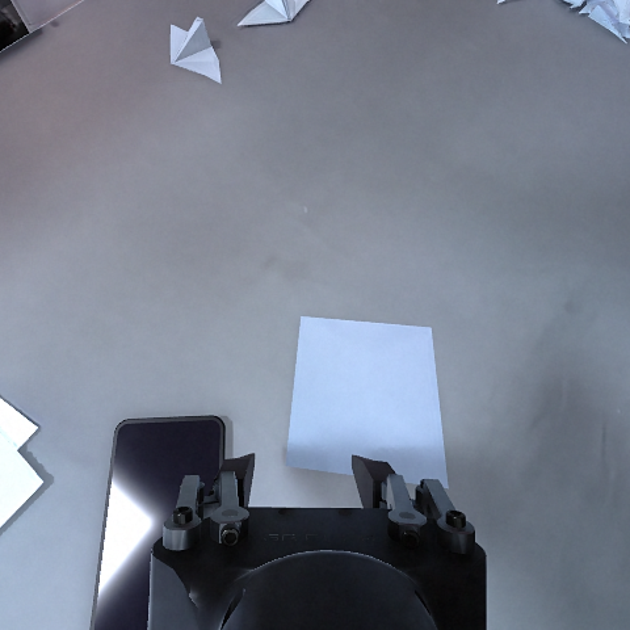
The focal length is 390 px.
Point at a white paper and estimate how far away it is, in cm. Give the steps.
Position in the image: (353, 406)
Edge pixels: (292, 392), (439, 407)
Size in the image = √((439 − 292)² + (407 − 392)²) = 148 px
Real size ≈ 10.0 cm
Distance = focal length × real size / size in the image = 390 × 10.0 / 148 = 26.4 cm
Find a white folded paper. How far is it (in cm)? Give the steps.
Position in the image: (184, 45)
Edge pixels: (170, 62), (213, 49)
Size in the image = √((213 − 170)² + (62 − 49)²) = 45 px
Real size ≈ 4.5 cm
Distance = focal length × real size / size in the image = 390 × 4.5 / 45 = 39.0 cm
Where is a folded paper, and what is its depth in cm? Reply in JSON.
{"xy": [604, 17], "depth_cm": 41.8}
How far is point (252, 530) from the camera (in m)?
0.116
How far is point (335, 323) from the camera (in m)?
0.284
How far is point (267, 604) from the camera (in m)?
0.072
